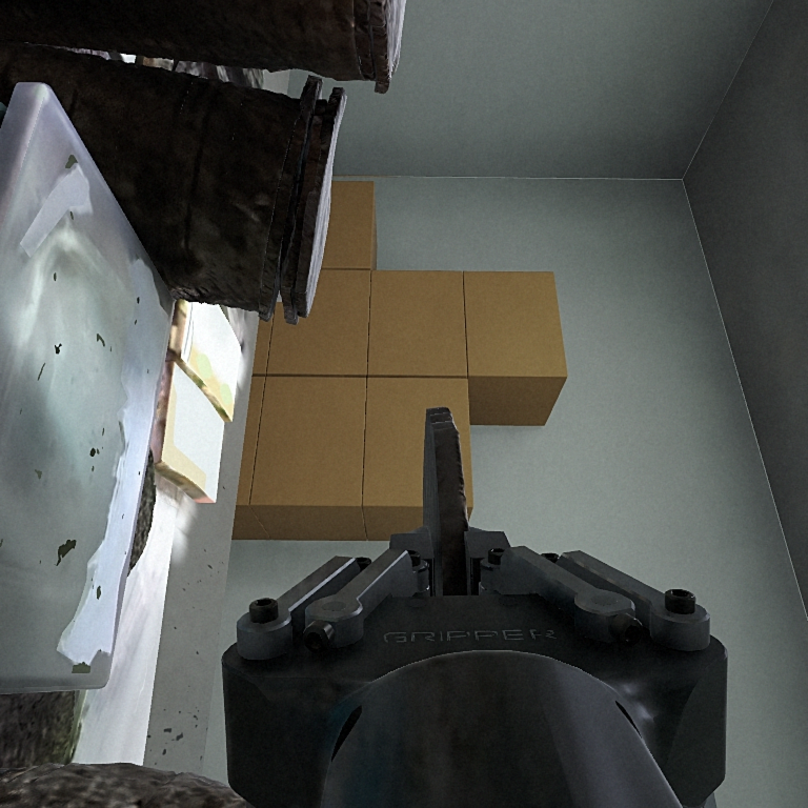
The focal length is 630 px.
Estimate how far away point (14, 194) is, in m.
0.334
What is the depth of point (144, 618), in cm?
95.8
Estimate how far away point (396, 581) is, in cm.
14.5
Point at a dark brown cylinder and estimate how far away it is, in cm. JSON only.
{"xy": [202, 186], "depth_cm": 49.1}
